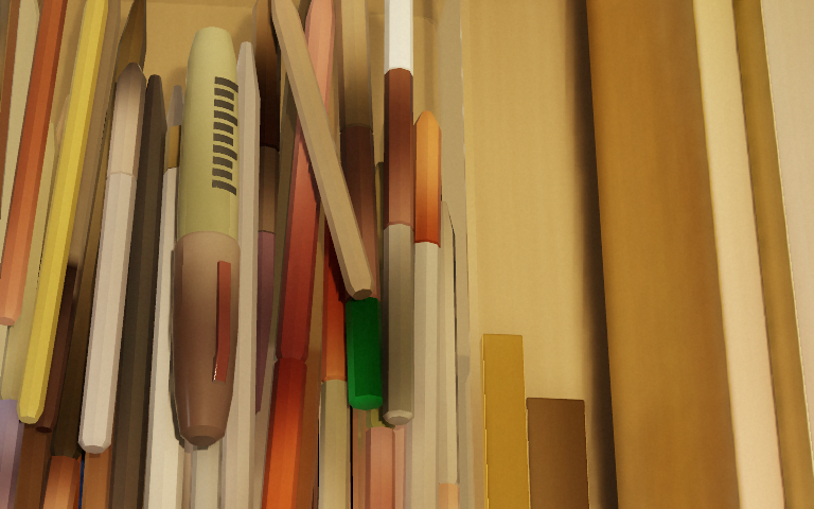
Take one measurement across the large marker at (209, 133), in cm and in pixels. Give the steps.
Actual size ≈ 1.8 cm
Endpoints: (181, 133), (239, 135)
Size in the image = √((239 - 181)² + (135 - 133)²) = 58 px
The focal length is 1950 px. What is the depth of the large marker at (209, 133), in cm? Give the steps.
Depth = focal length · actual size / size in the image = 1950 · 1.8 / 58 = 60.5 cm
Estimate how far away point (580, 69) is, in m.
0.706
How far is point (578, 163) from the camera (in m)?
0.687
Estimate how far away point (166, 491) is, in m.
0.568
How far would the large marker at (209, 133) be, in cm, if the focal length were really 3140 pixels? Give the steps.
Depth = focal length · actual size / size in the image = 3140 · 1.8 / 58 = 97.4 cm
